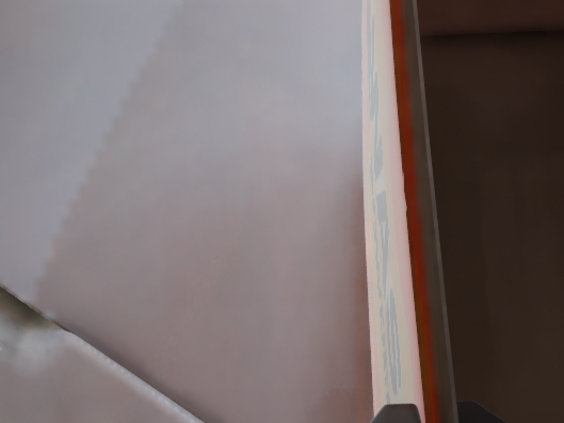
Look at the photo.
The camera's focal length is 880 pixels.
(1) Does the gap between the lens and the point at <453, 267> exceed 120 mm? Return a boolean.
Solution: True
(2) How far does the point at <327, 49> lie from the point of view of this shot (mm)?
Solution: Roughly 358 mm.
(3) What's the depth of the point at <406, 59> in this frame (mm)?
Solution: 113 mm from the camera.
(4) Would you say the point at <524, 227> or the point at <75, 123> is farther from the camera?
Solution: The farther one is the point at <75, 123>.
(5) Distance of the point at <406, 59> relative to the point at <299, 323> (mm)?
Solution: Approximately 228 mm.
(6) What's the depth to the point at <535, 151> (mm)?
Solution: 298 mm or so.
